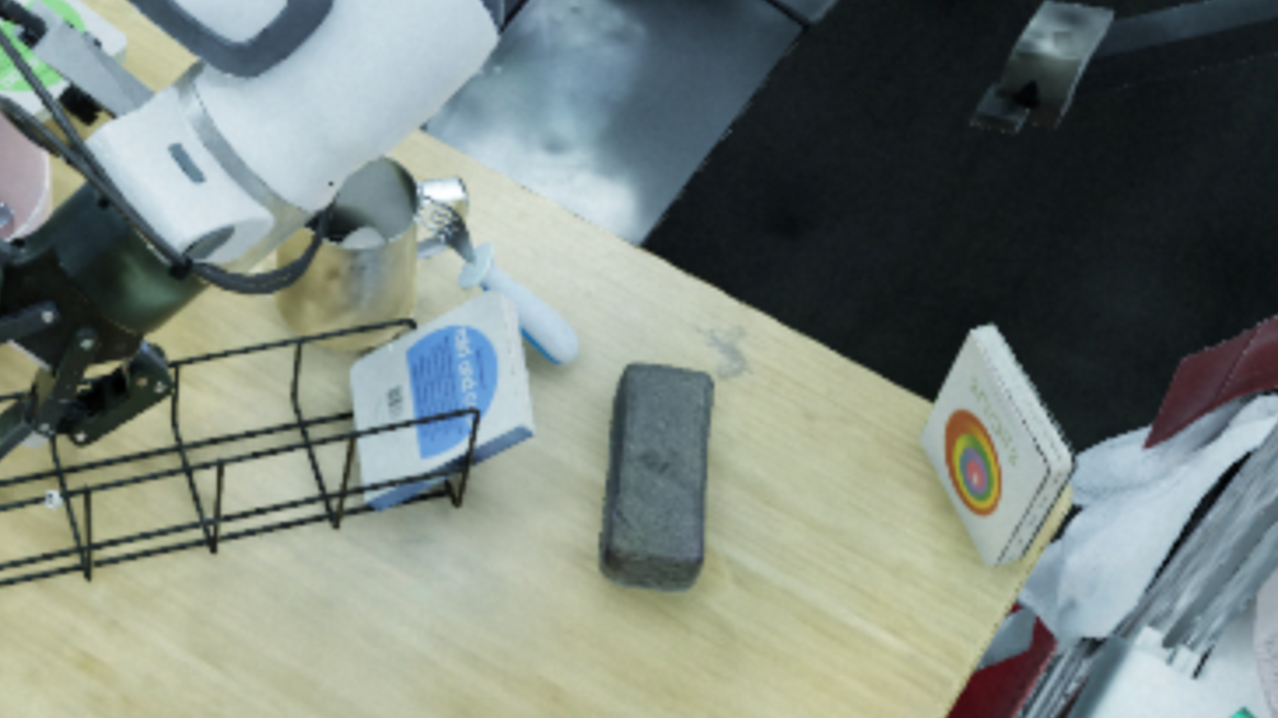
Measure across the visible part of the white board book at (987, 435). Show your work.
True size ≈ 9.6 cm
Edge pixels: (949, 372), (1042, 528)
Size in the image = √((1042 - 949)² + (528 - 372)²) = 182 px
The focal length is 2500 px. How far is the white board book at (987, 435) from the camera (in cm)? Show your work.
Distance = focal length × true size / size in the image = 2500 × 9.6 / 182 = 131.9 cm
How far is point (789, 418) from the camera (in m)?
1.38
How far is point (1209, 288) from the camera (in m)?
2.41
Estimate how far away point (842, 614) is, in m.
1.32
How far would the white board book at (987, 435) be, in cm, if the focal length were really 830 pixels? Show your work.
Distance = focal length × true size / size in the image = 830 × 9.6 / 182 = 43.8 cm
